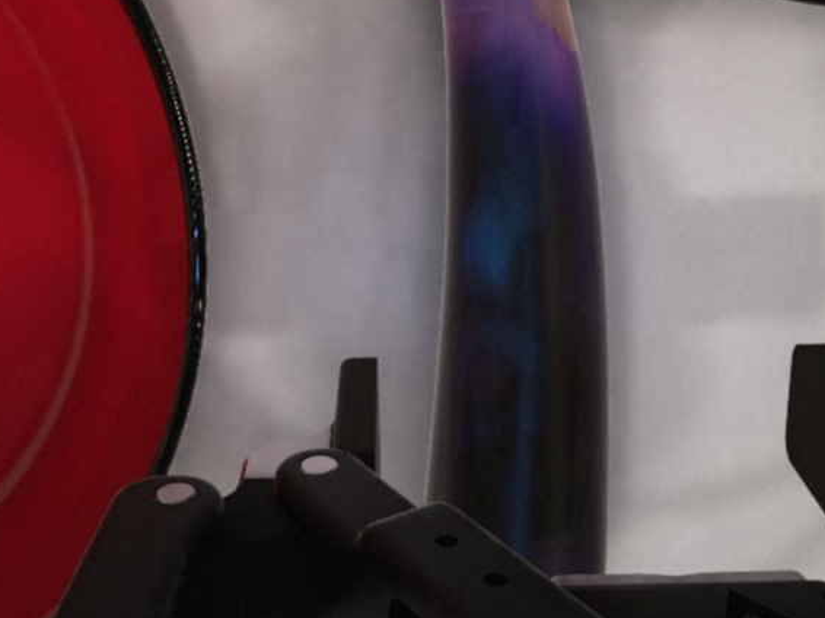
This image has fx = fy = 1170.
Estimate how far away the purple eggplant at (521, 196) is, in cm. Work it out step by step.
Real span ≈ 3.3 cm
Edges: (446, 194), (600, 199)
Span in the image = sqrt((600 - 446)^2 + (199 - 194)^2) = 154 px
Depth = focal length * real span / span in the image = 1170 * 3.3 / 154 = 25.1 cm
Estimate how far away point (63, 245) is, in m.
0.272
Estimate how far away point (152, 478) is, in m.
0.153
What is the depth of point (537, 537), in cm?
24.4
